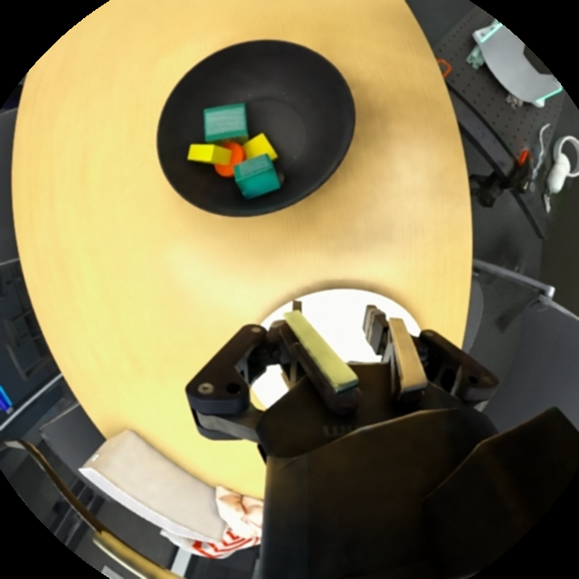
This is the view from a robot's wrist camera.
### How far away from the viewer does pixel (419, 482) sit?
1 inch

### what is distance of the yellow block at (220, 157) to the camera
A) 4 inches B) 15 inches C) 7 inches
C

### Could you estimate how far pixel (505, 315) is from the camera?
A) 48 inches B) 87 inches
A

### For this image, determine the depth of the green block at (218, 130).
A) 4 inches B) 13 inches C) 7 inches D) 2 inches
C

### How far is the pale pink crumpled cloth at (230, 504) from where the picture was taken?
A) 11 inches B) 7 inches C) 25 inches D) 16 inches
D

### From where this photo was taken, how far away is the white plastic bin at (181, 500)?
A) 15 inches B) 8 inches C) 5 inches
A

